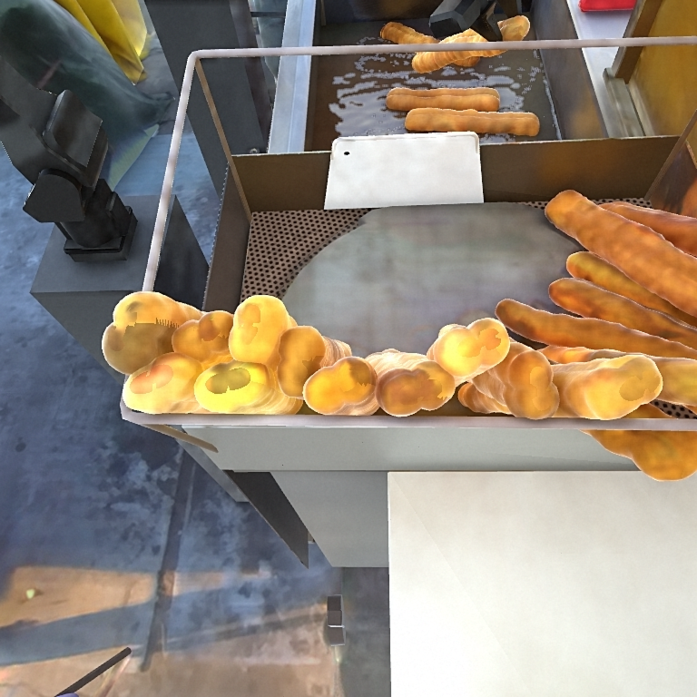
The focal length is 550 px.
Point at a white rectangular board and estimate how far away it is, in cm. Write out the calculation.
Pixel: (454, 159)
Edge pixels: (328, 173), (480, 166)
Size in pixels = sqrt((480 - 328)^2 + (173 - 166)^2) = 152 px
Actual size ≈ 16.1 cm
Distance from the camera = focal length * actual size / size in pixels = 550 * 16.1 / 152 = 58.3 cm
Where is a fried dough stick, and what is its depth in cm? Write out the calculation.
Pixel: (487, 343)
Edge pixels: (440, 365), (506, 330)
Size in pixels = sqrt((506 - 440)^2 + (365 - 330)^2) = 75 px
Actual size ≈ 3.8 cm
Distance from the camera = focal length * actual size / size in pixels = 550 * 3.8 / 75 = 27.9 cm
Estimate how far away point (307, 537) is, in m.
1.03
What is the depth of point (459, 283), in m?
0.57
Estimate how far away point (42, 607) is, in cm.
131.7
